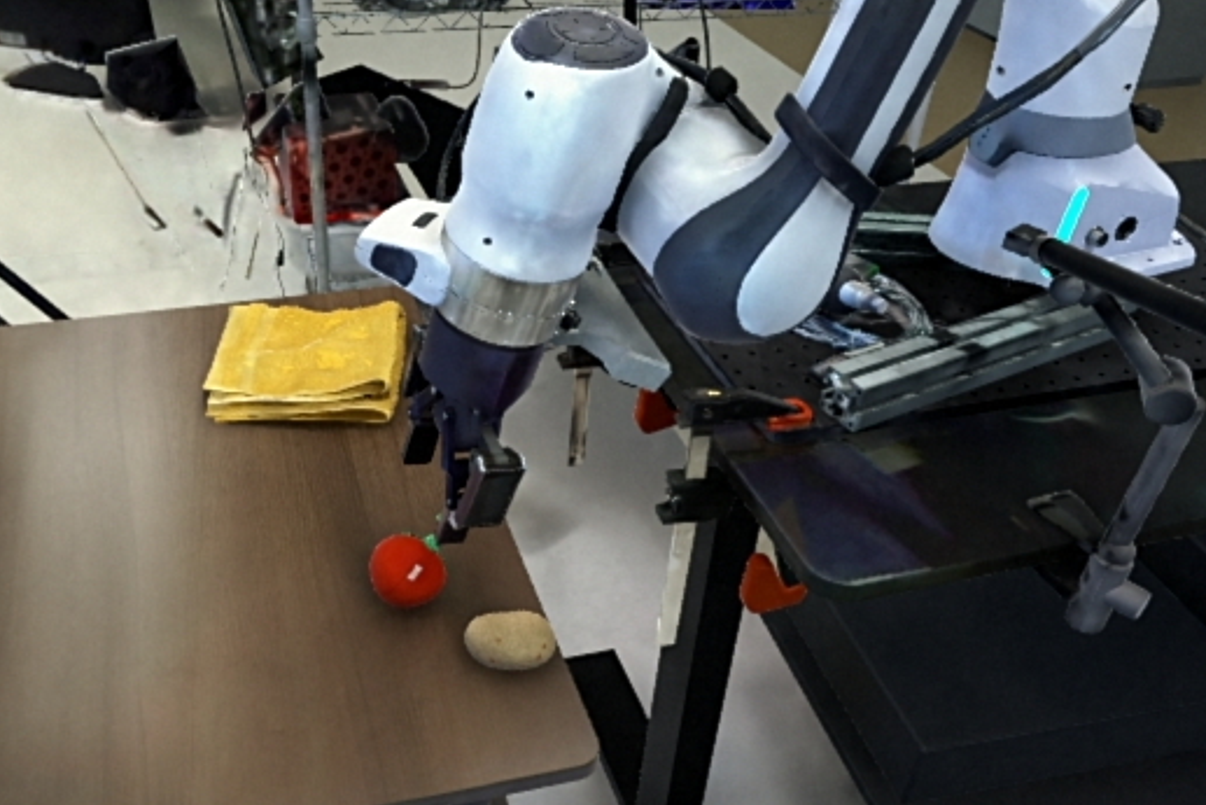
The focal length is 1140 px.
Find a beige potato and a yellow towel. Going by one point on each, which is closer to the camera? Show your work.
Beige potato: at (514, 628), depth ≈ 76.9 cm
Yellow towel: at (281, 360), depth ≈ 105.2 cm
Comparison: 76.9 < 105.2
Closer to the camera: beige potato
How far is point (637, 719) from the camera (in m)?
1.543
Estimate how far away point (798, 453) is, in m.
0.881
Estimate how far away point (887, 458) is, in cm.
87.8
